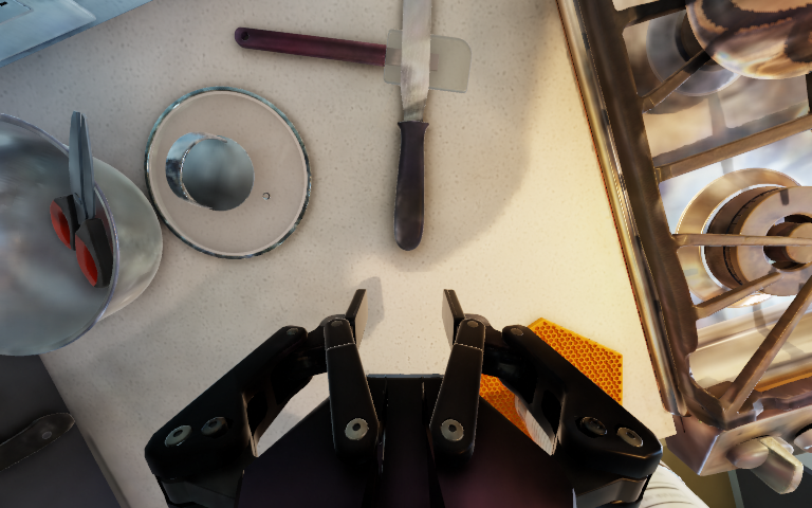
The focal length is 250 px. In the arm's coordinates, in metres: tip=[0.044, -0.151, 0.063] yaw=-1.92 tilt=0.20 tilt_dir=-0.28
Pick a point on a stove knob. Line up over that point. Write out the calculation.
Stove knob: at (757, 450)
Where the gripper would land: (406, 270)
Gap right in the picture ≈ 0.363 m
Gap up in the picture ≈ -0.181 m
Picture right, in the arm's axes = (cos(yaw), sin(yaw)) = (cos(-1.92), sin(-1.92)) = (-0.342, -0.940)
Picture up, in the arm's axes = (-sin(yaw), cos(yaw)) = (0.940, -0.342)
Move = gap right * picture right + gap up * picture up = 0.363 * (-0.342, -0.940) + (-0.181) * (0.940, -0.342) = (-0.294, -0.279) m
New position = tip + move = (0.044, -0.151) + (-0.294, -0.279) = (-0.250, -0.430) m
Length of the move = sqrt((-0.294)^2 + (-0.279)^2) = 0.405 m
Already lined up (within 0.02 m)? 0.405 >= 0.02, so no
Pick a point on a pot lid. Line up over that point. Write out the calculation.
Pot lid: at (231, 155)
Where the gripper would land: (406, 270)
Gap right in the picture ≈ -0.169 m
Gap up in the picture ≈ 0.116 m
Picture right, in the arm's axes = (cos(yaw), sin(yaw)) = (cos(-1.92), sin(-1.92)) = (-0.342, -0.940)
Picture up, in the arm's axes = (-sin(yaw), cos(yaw)) = (0.940, -0.342)
Move = gap right * picture right + gap up * picture up = -0.169 * (-0.342, -0.940) + 0.116 * (0.940, -0.342) = (0.167, 0.119) m
New position = tip + move = (0.044, -0.151) + (0.167, 0.119) = (0.211, -0.032) m
Length of the move = sqrt(0.167^2 + 0.119^2) = 0.205 m
Already lined up (within 0.02 m)? 0.205 >= 0.02, so no
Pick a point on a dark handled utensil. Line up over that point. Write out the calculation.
Dark handled utensil: at (418, 54)
Where the gripper would land: (406, 270)
Gap right in the picture ≈ 0.011 m
Gap up in the picture ≈ 0.214 m
Picture right, in the arm's axes = (cos(yaw), sin(yaw)) = (cos(-1.92), sin(-1.92)) = (-0.342, -0.940)
Picture up, in the arm's axes = (-sin(yaw), cos(yaw)) = (0.940, -0.342)
Move = gap right * picture right + gap up * picture up = 0.011 * (-0.342, -0.940) + 0.214 * (0.940, -0.342) = (0.197, -0.084) m
New position = tip + move = (0.044, -0.151) + (0.197, -0.084) = (0.241, -0.235) m
Length of the move = sqrt(0.197^2 + (-0.084)^2) = 0.214 m
Already lined up (within 0.02 m)? 0.214 >= 0.02, so no
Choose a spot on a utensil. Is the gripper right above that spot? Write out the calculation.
Utensil: at (85, 228)
Where the gripper would land: (406, 270)
Gap right in the picture ≈ -0.280 m
Gap up in the picture ≈ 0.047 m
Picture right, in the arm's axes = (cos(yaw), sin(yaw)) = (cos(-1.92), sin(-1.92)) = (-0.342, -0.940)
Picture up, in the arm's axes = (-sin(yaw), cos(yaw)) = (0.940, -0.342)
Move = gap right * picture right + gap up * picture up = -0.280 * (-0.342, -0.940) + 0.047 * (0.940, -0.342) = (0.140, 0.247) m
New position = tip + move = (0.044, -0.151) + (0.140, 0.247) = (0.184, 0.096) m
Length of the move = sqrt(0.140^2 + 0.247^2) = 0.284 m
Lined up (within 0.02 m)? 0.284 >= 0.02, so no
